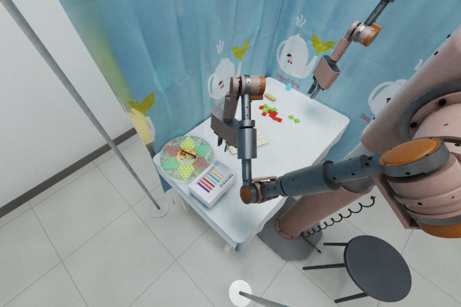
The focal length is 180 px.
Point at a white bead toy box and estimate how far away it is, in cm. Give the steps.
Position in the image: (213, 190)
Edge pixels: (197, 198), (227, 166)
Apparent span = √((227 - 197)² + (198 - 166)²) = 44 px
Actual span ≈ 19.5 cm
Depth = focal length × actual span / apparent span = 180 × 19.5 / 44 = 79.8 cm
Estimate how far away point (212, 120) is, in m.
0.690
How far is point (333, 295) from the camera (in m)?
1.286
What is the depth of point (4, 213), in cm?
153.5
